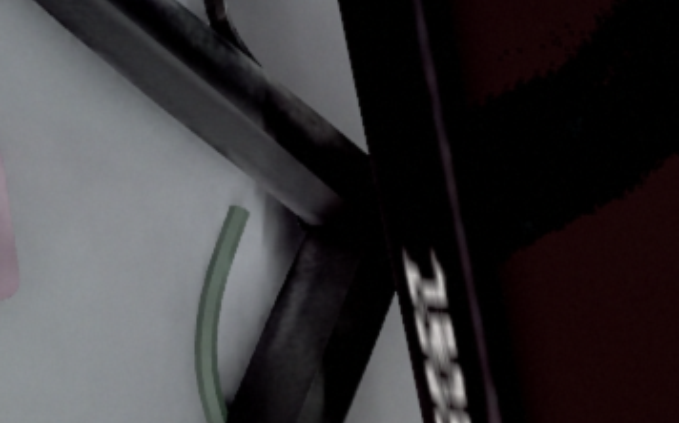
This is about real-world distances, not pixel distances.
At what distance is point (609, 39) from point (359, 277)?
140 millimetres

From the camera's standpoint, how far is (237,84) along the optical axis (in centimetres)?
24.0

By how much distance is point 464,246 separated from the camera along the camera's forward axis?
0.501ft

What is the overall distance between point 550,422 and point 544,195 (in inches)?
1.26

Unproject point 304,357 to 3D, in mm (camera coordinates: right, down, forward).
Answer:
(-8, 33, 262)

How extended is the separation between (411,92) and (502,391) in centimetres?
4.2

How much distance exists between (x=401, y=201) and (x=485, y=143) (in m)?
0.015

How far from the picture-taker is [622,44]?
131 millimetres

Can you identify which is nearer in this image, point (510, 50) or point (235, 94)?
point (510, 50)

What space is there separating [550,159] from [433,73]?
0.019 metres

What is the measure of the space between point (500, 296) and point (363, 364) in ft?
0.372

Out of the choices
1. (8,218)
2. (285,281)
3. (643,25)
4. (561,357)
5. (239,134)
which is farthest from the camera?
(285,281)

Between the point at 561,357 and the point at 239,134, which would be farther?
the point at 239,134

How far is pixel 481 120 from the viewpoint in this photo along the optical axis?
14.8cm

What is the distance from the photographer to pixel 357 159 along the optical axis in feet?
0.864

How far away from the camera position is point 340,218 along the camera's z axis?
272mm

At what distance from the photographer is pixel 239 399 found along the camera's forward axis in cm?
26.7

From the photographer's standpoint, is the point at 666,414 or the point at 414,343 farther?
the point at 414,343

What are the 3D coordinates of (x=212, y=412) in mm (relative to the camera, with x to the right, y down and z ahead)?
(-29, 46, 265)

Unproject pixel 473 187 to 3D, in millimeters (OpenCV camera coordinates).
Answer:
(18, -3, 152)

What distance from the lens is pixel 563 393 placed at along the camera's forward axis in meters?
0.152

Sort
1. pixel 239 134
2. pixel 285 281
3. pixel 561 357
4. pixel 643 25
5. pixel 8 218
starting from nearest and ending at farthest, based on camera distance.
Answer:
pixel 643 25, pixel 561 357, pixel 8 218, pixel 239 134, pixel 285 281

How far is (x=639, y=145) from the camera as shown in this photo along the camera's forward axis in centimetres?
13.3
